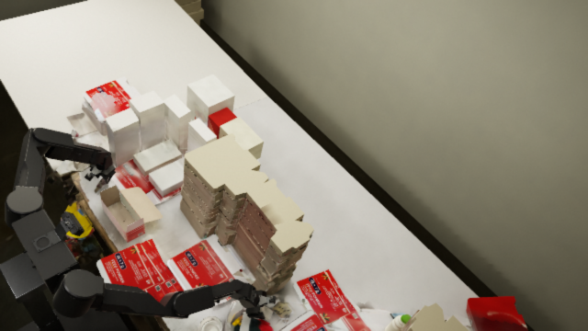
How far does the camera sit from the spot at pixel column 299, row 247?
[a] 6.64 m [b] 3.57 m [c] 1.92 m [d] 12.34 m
[c] 1.92 m

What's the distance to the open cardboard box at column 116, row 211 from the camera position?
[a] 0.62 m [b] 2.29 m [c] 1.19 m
[b] 2.29 m

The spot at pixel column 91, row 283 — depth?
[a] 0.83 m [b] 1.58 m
[b] 1.58 m

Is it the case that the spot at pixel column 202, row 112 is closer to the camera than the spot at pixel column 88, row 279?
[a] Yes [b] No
[b] No

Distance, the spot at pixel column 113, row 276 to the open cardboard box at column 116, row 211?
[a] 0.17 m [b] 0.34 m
[b] 0.34 m

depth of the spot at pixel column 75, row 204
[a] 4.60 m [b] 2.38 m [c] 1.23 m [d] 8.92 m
[b] 2.38 m

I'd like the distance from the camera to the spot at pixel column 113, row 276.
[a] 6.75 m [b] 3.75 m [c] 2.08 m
[c] 2.08 m

